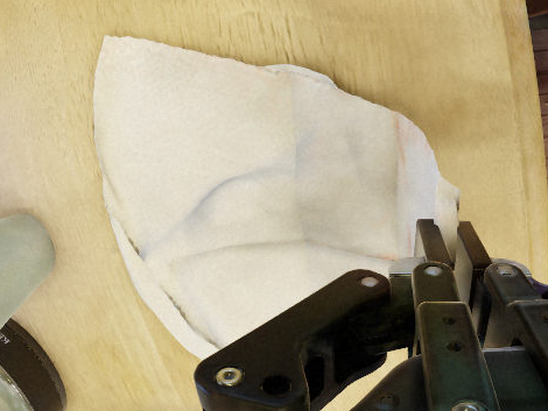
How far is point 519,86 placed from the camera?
0.23 metres

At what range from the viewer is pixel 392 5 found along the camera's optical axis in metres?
0.24

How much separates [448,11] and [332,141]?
0.326 feet

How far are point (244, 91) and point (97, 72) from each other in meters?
0.11

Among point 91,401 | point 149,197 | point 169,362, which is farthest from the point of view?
point 91,401

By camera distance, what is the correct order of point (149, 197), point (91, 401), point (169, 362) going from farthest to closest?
point (91, 401) → point (169, 362) → point (149, 197)

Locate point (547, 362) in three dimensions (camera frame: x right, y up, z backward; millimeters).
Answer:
(52, -32, -75)

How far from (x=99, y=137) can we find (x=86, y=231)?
0.08 meters

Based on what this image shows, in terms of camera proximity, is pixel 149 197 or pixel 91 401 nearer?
pixel 149 197

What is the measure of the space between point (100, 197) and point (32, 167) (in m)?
0.07

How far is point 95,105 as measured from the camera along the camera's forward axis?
293mm

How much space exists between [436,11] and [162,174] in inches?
7.72

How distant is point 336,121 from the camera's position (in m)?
0.24

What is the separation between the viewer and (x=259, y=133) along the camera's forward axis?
0.27 metres

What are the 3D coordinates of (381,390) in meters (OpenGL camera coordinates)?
(0.020, -0.036, -0.083)

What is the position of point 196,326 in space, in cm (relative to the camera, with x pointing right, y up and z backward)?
(-6.0, -8.9, -33.4)

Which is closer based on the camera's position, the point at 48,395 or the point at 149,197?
the point at 149,197

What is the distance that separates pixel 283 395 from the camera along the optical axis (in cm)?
8.1

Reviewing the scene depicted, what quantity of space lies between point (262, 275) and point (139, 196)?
0.10 metres

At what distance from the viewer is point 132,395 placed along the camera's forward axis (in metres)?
0.38

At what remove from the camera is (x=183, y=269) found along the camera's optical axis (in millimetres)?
319

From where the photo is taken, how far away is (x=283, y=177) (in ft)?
0.90
